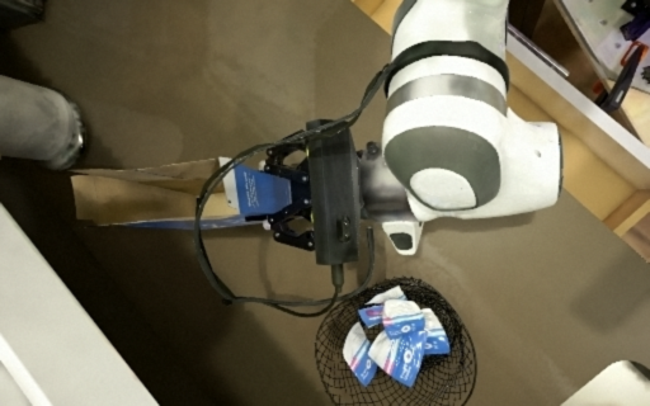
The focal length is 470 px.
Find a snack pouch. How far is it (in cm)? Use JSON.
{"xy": [409, 316], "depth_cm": 62.6}
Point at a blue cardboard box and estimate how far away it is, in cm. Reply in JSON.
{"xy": [103, 190], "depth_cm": 52.7}
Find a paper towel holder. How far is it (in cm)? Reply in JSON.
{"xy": [75, 144], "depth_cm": 82.4}
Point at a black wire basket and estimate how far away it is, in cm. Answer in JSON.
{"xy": [410, 297], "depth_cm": 66.9}
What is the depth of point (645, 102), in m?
0.679
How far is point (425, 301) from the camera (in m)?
0.664
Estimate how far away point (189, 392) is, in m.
0.747
